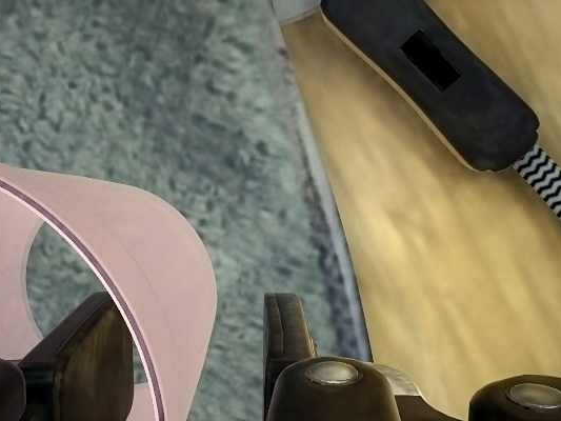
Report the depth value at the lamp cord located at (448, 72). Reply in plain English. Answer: About 5 inches.
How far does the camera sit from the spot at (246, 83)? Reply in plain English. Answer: Approximately 5 inches.
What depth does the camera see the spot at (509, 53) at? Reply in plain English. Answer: Roughly 6 inches from the viewpoint.
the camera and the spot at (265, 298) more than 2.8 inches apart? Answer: yes
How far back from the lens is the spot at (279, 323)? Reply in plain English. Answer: That's 3 inches.
